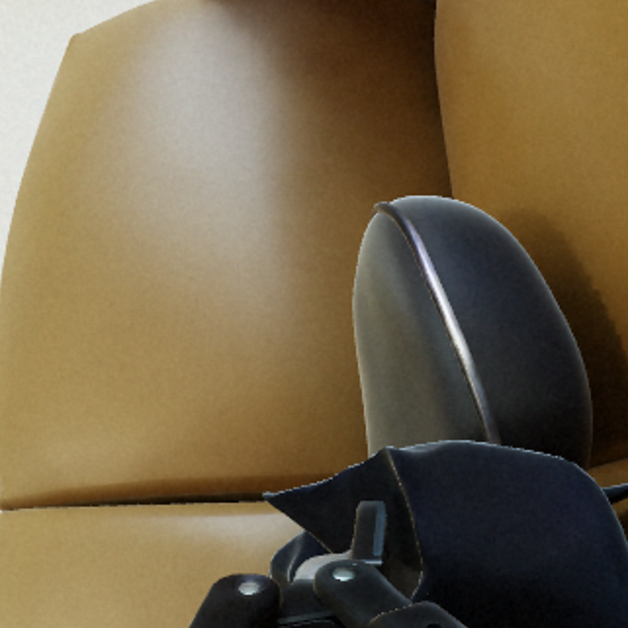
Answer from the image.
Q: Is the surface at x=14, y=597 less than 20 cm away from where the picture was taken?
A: no
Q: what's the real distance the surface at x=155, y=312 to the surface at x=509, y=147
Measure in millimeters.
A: around 280 mm
